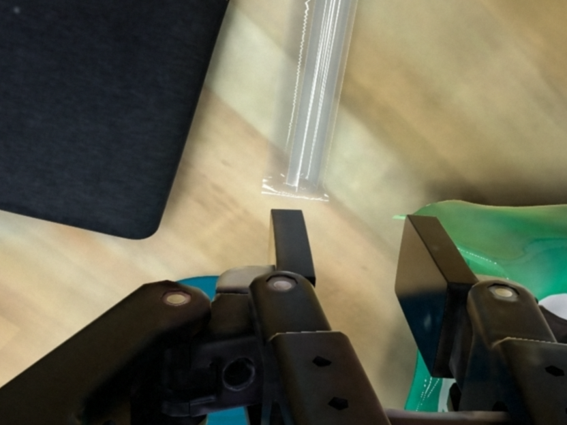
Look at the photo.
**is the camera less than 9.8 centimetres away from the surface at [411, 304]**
no

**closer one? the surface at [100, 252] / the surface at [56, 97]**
surface at [56, 97]

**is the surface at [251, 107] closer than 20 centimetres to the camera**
no

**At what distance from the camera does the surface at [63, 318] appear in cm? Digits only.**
28.5

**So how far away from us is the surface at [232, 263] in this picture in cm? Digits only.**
27.3

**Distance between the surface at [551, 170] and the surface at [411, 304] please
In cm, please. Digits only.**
12.3

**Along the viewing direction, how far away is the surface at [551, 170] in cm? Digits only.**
25.6

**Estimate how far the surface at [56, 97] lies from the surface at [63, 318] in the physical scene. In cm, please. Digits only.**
10.5

